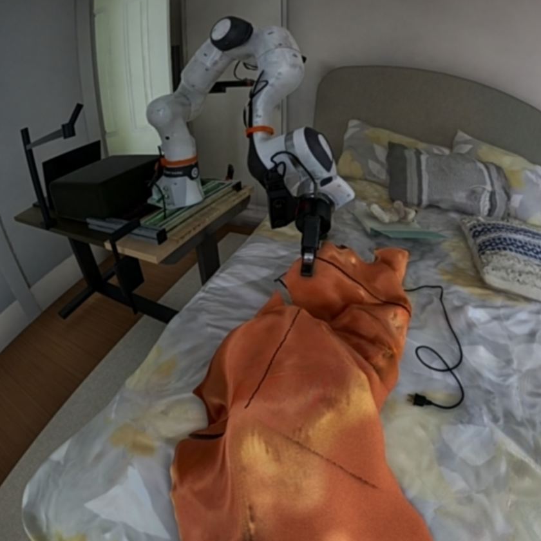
The distance from the camera to the grey striped pillow at column 482, row 193 is 1.14 m.
The distance from the camera to the white plush toy at column 387, row 213 is 1.03 m.
The distance from the camera to the spot at column 529, row 236 is 0.85 m.
The distance from the camera to the teal book at column 371, row 228 is 1.01 m.
The distance from the camera to the orange blanket at column 309, row 481 is 0.30 m.
The distance from the camera to the spot at column 518, row 107 is 1.20 m.
Measured from the camera, the farther of the spot at column 454, row 525 and the spot at column 74, row 418 is the spot at column 74, row 418.
